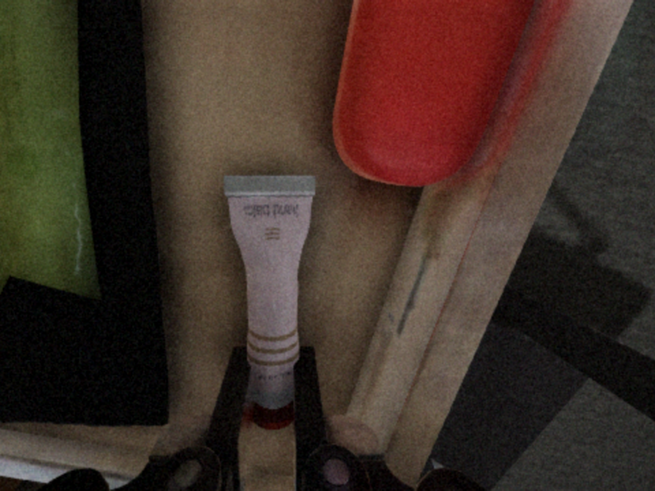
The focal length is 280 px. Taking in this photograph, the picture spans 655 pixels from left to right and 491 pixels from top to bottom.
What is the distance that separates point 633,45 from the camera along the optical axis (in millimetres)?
785

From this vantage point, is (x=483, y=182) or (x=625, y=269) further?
(x=625, y=269)

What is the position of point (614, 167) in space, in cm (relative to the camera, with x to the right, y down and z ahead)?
(72.9, -20.5, 85.8)

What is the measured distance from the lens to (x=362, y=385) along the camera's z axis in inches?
4.25

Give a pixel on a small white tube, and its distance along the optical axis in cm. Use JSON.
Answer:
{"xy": [261, 209], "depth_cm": 7.5}

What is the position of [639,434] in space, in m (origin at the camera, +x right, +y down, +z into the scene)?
(1.022, 0.637, 1.119)

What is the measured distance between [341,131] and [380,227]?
37mm

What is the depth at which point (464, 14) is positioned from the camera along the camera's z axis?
6.7 cm

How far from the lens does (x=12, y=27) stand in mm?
56

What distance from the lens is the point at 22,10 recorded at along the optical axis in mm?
56

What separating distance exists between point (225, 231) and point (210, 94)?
0.042m

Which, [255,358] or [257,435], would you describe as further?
[257,435]

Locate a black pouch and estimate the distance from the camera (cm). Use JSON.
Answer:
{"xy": [67, 362], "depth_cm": 8.1}

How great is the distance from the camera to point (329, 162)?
9.1cm

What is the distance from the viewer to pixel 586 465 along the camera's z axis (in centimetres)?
113.0

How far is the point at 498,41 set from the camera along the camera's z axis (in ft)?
0.227

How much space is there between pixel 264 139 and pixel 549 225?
0.998 metres

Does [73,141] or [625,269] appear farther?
[625,269]

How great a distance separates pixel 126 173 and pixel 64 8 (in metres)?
0.039
